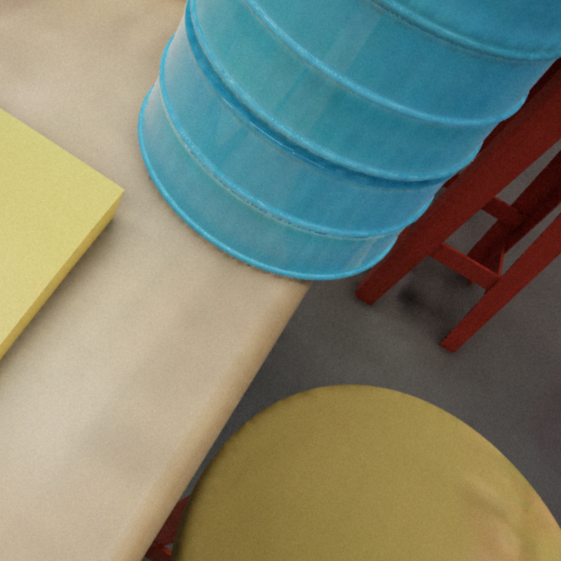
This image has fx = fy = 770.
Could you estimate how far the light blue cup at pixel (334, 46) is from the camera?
About 5.2 in.
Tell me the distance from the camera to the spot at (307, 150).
About 5.9 in.
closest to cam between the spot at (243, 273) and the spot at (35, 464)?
The spot at (35, 464).
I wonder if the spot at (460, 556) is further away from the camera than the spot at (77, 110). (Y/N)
Y.
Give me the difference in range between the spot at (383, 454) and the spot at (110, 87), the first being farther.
About 15.2 in.
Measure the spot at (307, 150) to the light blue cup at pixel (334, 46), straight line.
About 0.9 in.
